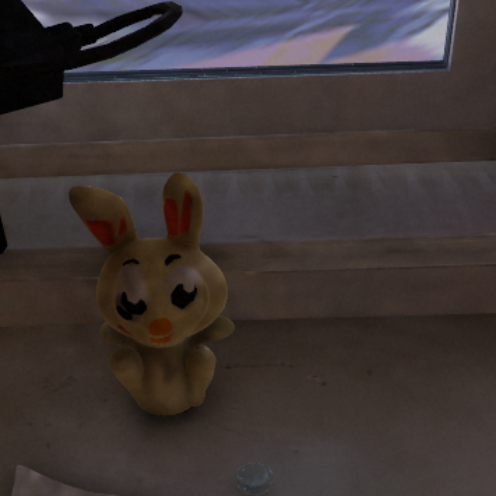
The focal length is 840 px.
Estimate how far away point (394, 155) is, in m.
0.50
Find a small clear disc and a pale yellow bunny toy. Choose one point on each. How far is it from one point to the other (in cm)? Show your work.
Small clear disc: at (256, 484), depth ≈ 38.4 cm
Pale yellow bunny toy: at (151, 313), depth ≈ 38.0 cm
Offset across the image ≈ 9.1 cm
Depth offset = 38.4 - 38.0 = 0.4 cm
Total distance = sqrt(offset across the image^2 + depth offset^2) = sqrt(9.1^2 + 0.4^2) = 9.1 cm
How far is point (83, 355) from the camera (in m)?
0.48
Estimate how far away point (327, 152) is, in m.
0.50
